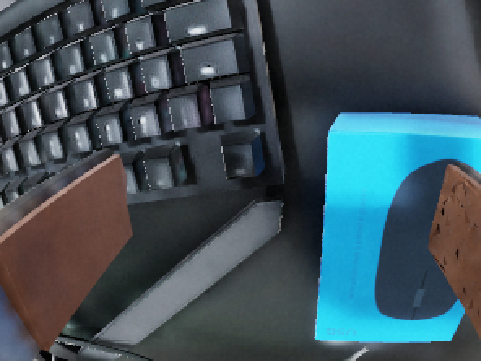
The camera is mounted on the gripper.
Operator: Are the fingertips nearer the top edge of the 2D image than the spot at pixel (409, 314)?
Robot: yes
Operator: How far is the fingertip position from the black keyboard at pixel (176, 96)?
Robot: 7.7 cm
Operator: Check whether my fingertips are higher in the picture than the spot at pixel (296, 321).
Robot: yes
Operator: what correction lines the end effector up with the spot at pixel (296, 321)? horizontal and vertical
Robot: right 1.0 cm / down 14.8 cm
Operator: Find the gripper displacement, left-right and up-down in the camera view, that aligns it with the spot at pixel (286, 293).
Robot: right 0.2 cm / down 11.8 cm
